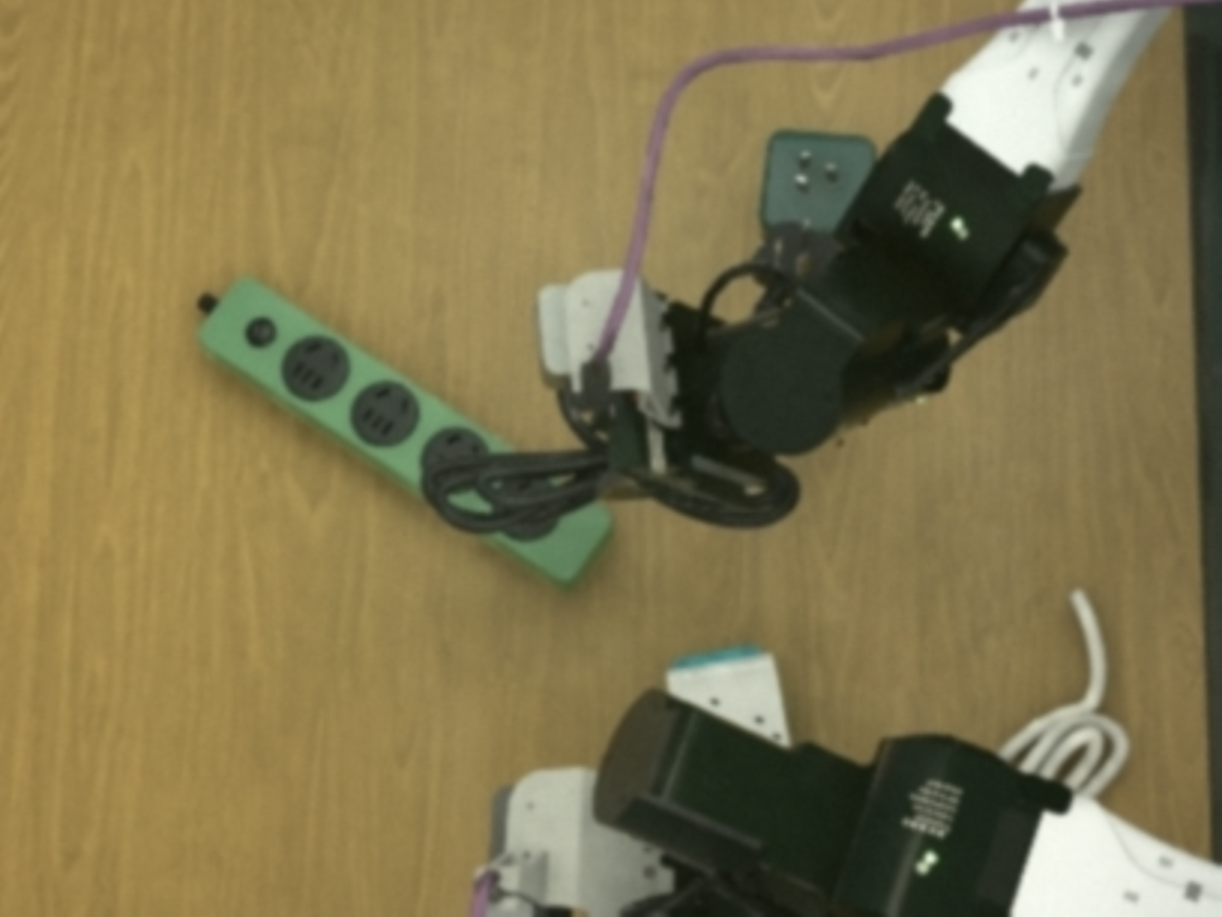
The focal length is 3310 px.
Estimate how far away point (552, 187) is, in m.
1.787
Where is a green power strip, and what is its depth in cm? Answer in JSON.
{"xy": [274, 355], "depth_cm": 174.0}
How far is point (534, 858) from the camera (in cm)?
132.2
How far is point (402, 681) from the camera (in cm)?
170.2
